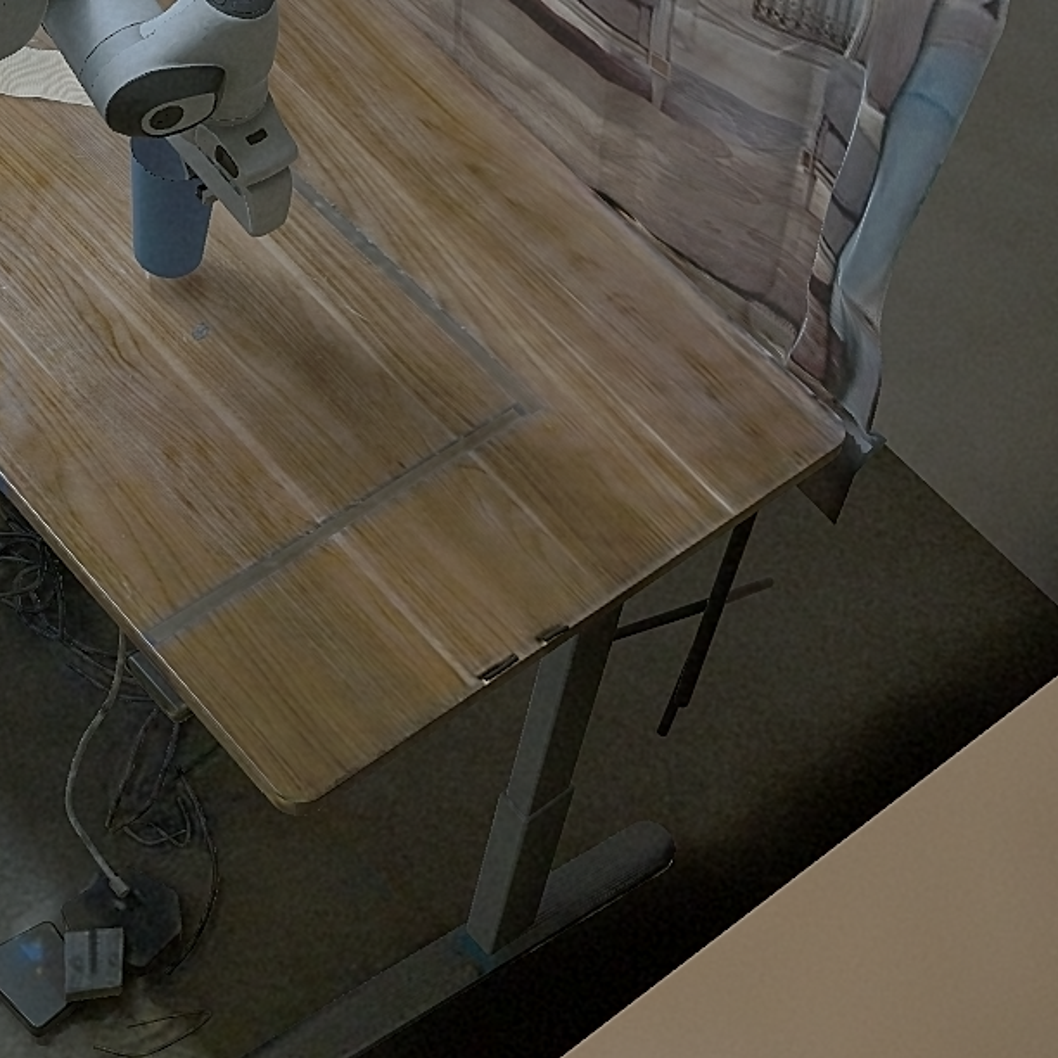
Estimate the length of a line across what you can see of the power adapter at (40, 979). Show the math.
Physical span: about 12.1 cm
Edges: (8, 940), (69, 1014)
Span in the image = sqrt((69 - 8)^2 + (1014 - 940)^2) = 96 px
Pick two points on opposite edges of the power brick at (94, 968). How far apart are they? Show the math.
Physical span: about 8.6 cm
Edges: (94, 928), (94, 997)
Span in the image = 997 - 928 = 69 px
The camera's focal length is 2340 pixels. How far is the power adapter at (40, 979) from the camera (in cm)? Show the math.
Depth = focal length * physical span / span in the image = 2340 * 12.1 / 96 = 294.9 cm
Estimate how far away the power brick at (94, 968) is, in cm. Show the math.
Depth = focal length * physical span / span in the image = 2340 * 8.6 / 69 = 291.7 cm
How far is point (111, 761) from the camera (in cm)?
308.5
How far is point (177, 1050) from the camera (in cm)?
287.0
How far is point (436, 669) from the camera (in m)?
2.204
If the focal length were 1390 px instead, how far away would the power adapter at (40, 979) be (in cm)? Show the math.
Depth = focal length * physical span / span in the image = 1390 * 12.1 / 96 = 175.2 cm
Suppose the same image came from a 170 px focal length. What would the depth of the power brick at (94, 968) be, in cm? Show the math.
Depth = focal length * physical span / span in the image = 170 * 8.6 / 69 = 21.2 cm
